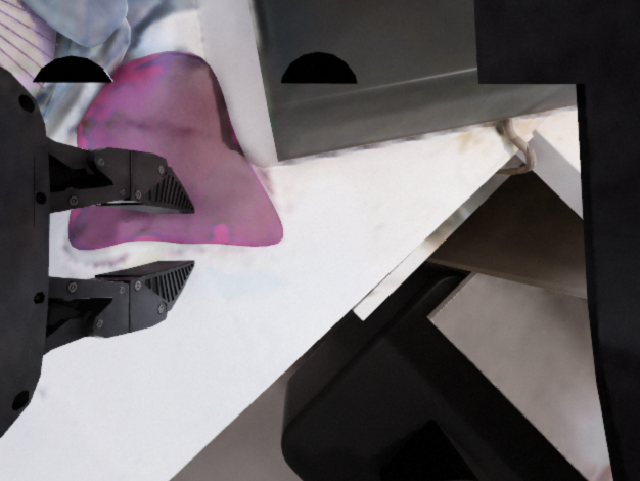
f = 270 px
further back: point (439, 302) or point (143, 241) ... Point (439, 302)
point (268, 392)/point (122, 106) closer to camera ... Point (122, 106)
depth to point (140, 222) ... 19.0 centimeters
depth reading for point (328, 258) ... 21.1 centimeters
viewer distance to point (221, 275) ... 20.4 centimeters
